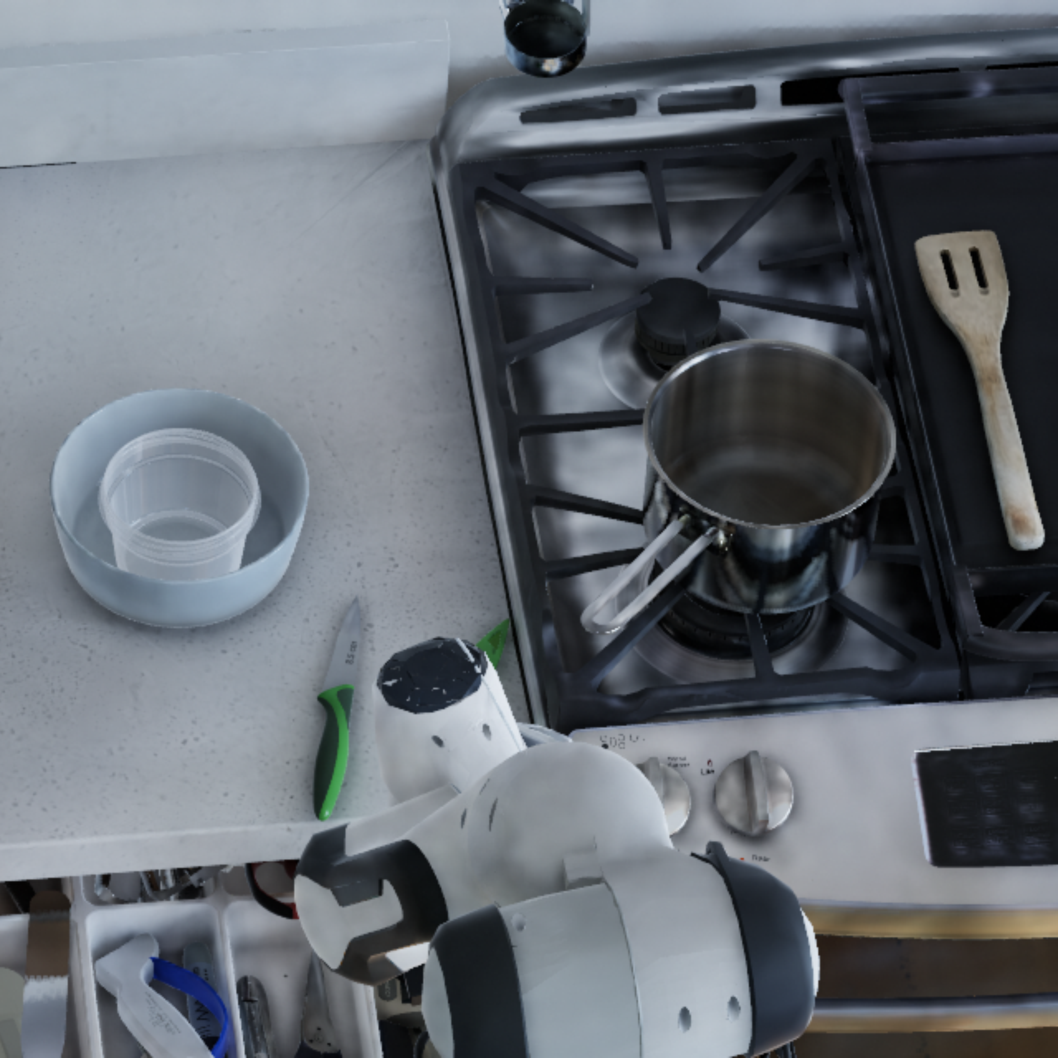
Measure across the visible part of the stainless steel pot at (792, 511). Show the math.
Physical span ≈ 19.1 cm
Edge pixels: (718, 606), (799, 343)
Apparent span = √((799 − 718)² + (606 − 343)²) = 275 px
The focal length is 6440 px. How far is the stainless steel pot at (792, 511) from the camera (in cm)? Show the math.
Depth = focal length × physical span ÷ apparent span = 6440 × 19.1 ÷ 275 = 447.3 cm
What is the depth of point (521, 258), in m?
4.67
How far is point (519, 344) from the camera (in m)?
4.53
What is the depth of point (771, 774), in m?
4.29
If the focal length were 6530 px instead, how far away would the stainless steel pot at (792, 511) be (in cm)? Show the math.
Depth = focal length × physical span ÷ apparent span = 6530 × 19.1 ÷ 275 = 453.5 cm
